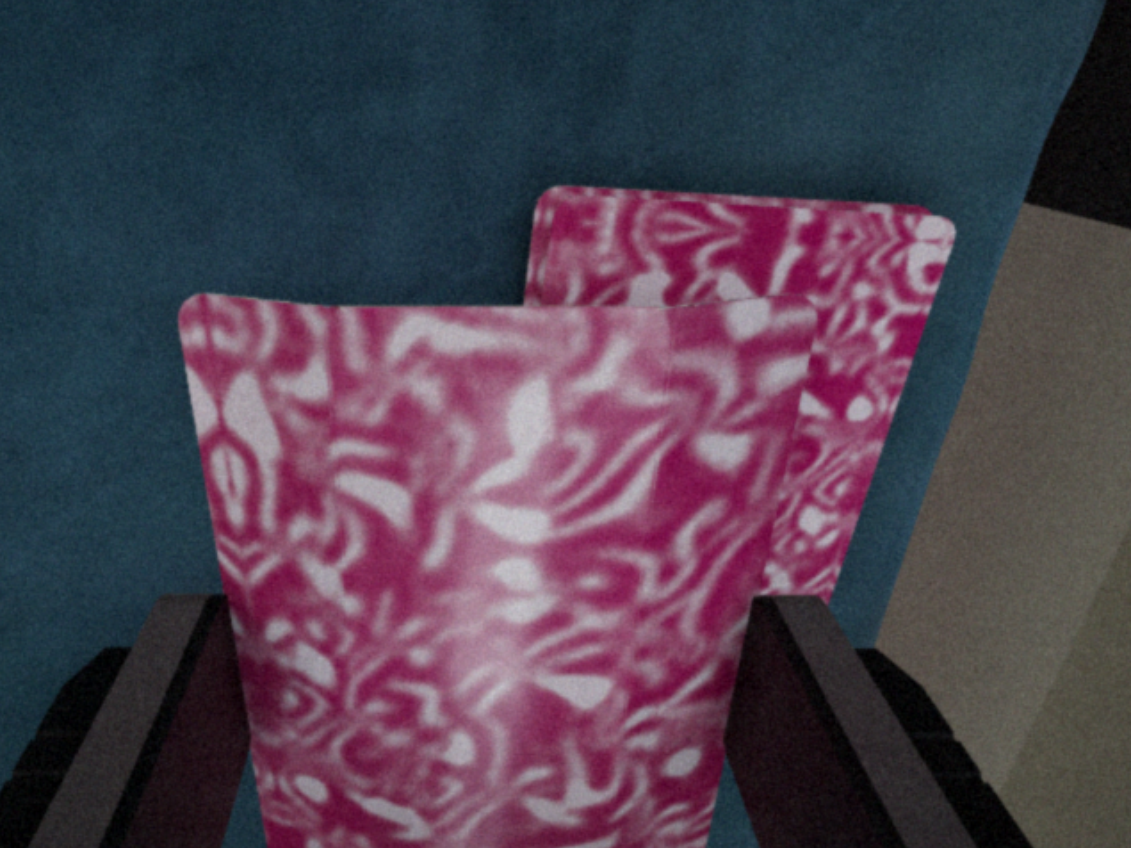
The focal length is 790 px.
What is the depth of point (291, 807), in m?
0.094
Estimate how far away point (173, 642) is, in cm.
7.4
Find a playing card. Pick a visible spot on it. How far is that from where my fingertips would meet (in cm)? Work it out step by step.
Where the fingertips would meet: pixel (489, 679), depth ≈ 8.5 cm
Playing card: pixel (581, 597), depth ≈ 7.6 cm
Ahead = object depth - fingertip depth = 7.6 - 8.5 = -0.9 cm
Right of the fingertips ≈ 0.9 cm
Down from the fingertips ≈ -1.1 cm
Straight-line distance = sqrt(ahead^2 + right^2 + down^2) = sqrt((-0.9)^2 + 0.9^2 + (-1.1)^2) = 1.7 cm
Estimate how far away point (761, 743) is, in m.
0.079
